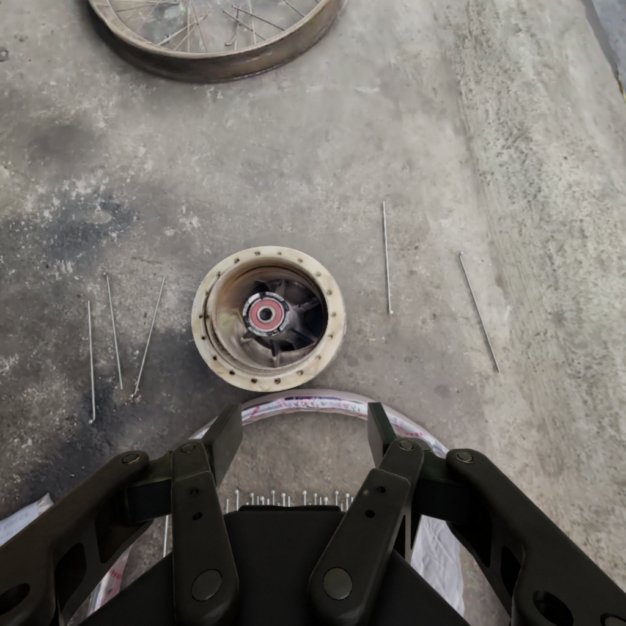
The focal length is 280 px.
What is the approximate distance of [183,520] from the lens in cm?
7.0

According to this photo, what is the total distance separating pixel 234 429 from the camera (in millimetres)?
139

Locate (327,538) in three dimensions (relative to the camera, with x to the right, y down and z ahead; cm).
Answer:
(0.4, 5.7, 7.1)

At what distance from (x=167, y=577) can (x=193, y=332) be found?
0.830 feet

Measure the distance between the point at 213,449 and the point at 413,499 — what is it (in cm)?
7.8

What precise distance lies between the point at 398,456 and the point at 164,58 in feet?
1.997

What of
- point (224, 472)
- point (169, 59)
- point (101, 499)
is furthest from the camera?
point (169, 59)

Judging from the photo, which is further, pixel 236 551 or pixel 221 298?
pixel 221 298

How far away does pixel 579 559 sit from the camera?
0.061m

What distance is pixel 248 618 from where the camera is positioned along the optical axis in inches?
2.17

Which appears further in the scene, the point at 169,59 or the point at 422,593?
the point at 169,59

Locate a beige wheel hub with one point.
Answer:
(261,339)

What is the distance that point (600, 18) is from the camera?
46.2cm

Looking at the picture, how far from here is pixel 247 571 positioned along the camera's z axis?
6.4 cm

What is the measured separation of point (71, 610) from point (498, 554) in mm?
116

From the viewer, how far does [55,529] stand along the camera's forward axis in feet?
0.240

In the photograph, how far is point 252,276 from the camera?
32.8 cm

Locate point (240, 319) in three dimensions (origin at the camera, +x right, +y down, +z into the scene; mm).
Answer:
(-93, 8, 360)
